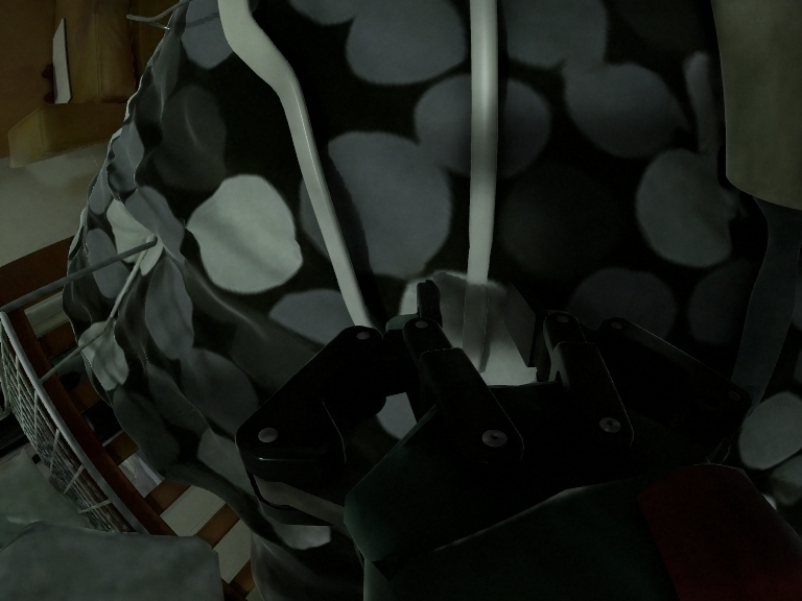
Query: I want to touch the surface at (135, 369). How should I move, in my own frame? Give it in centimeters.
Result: Left by 33.9 cm, then down by 16.7 cm, then forward by 17.3 cm.
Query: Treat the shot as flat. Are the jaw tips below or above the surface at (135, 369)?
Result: Above.
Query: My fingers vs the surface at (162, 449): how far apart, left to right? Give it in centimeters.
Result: Left by 29.6 cm.
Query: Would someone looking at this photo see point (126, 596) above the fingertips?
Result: No.
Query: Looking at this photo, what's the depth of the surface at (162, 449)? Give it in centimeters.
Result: 37.1 cm.
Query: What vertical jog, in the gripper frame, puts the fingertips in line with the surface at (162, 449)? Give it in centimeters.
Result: Down by 23.6 cm.
